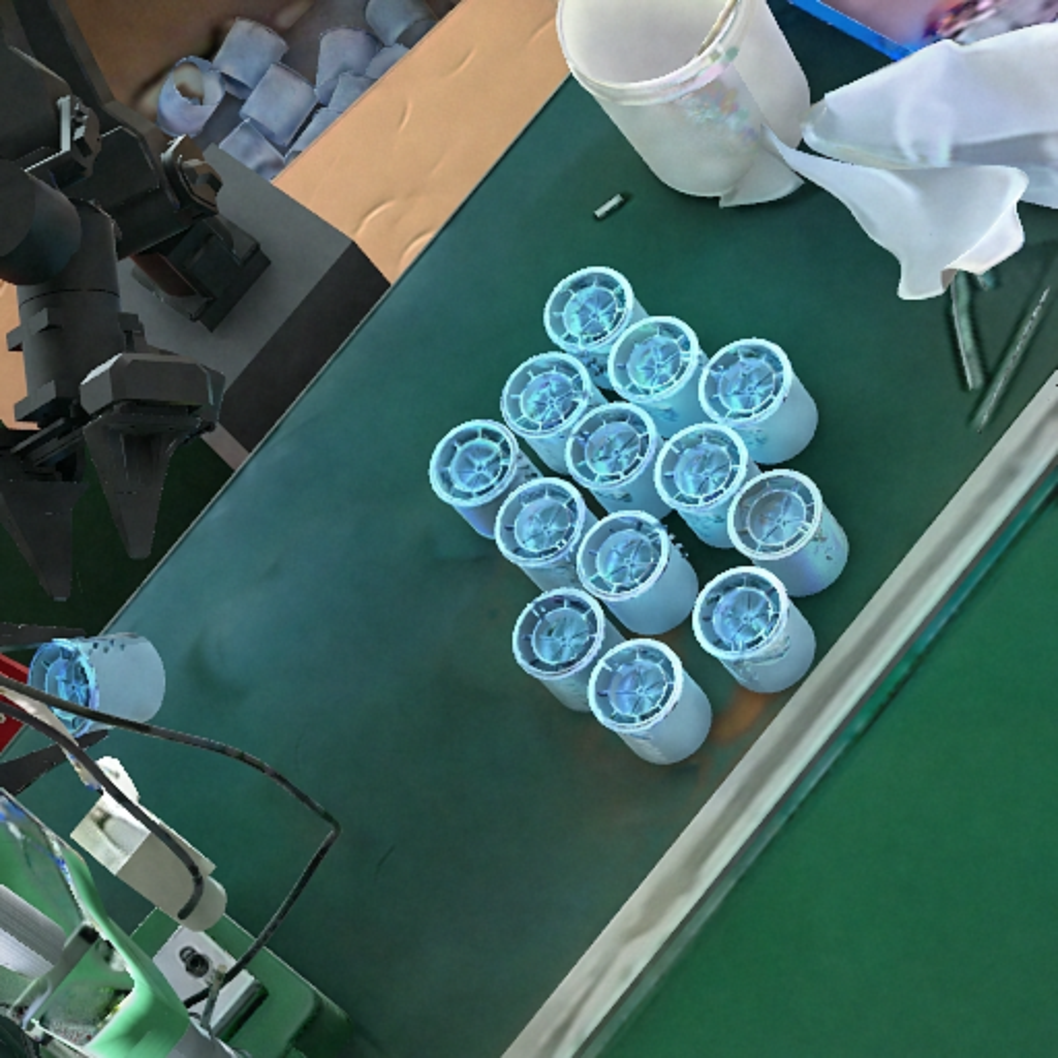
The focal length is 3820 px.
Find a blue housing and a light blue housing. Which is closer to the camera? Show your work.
Blue housing: at (290, 94), depth ≈ 332.5 cm
Light blue housing: at (563, 629), depth ≈ 213.8 cm
Depths: 213.8 < 332.5
Closer: light blue housing
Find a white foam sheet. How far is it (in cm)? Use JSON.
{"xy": [899, 122], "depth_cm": 219.2}
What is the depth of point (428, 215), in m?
2.714
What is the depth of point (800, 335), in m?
2.213
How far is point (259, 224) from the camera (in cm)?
240.5
